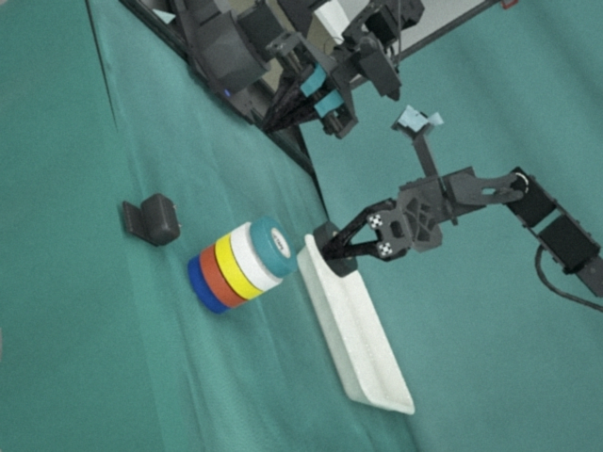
### Say which is more distant from the camera: the white container at pixel 346,342 or the teal tape at pixel 276,258.
The white container.

### I want to know how far the red orange tape at pixel 228,298 is from the camera. In mm, please.
About 780 millimeters.

### The white tape at pixel 256,272: less than 400 millimeters from camera? Return a boolean.
false

### How far away from the viewer does the surface at 212,169 sit in mm?
It's 1038 millimeters away.

### Roughly how far is the surface at 192,205 from the yellow tape at pixel 231,262 in the actual scene in mm?
Straight line: 166 millimeters.

### How far off is the yellow tape at pixel 231,262 from whoever took this picture in mm?
768 millimeters or so.

### How far away does the surface at 192,205 sit from the point where this was shot in mm?
The surface at 192,205 sits about 907 millimeters away.

### Looking at this photo, what's the depth of the surface at 467,308 in mm?
That's 1322 millimeters.

